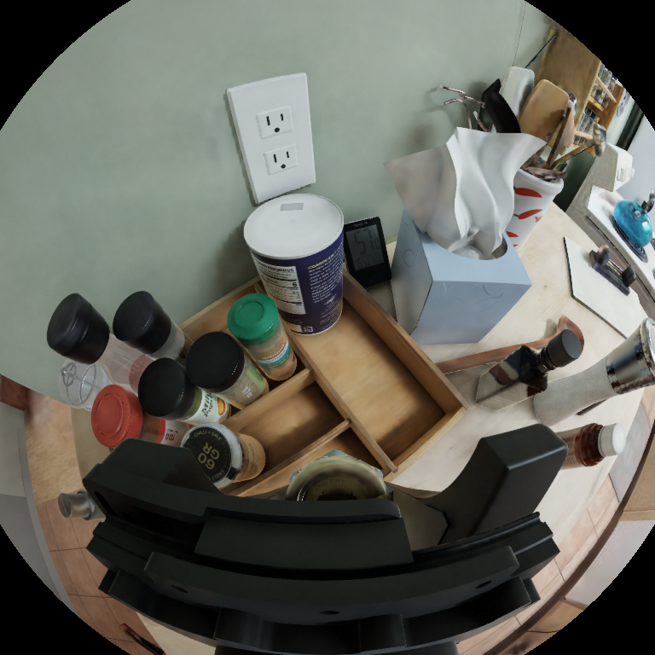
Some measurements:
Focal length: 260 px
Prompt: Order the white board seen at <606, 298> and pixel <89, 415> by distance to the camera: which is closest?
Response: Pixel <89, 415>.

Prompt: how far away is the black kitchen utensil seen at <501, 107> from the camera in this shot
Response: 6.2 inches.

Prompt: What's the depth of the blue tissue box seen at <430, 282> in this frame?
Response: 8.1 inches.

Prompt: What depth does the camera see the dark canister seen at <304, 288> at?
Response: 9.1 inches.

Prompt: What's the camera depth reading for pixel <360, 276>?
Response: 13.4 inches.

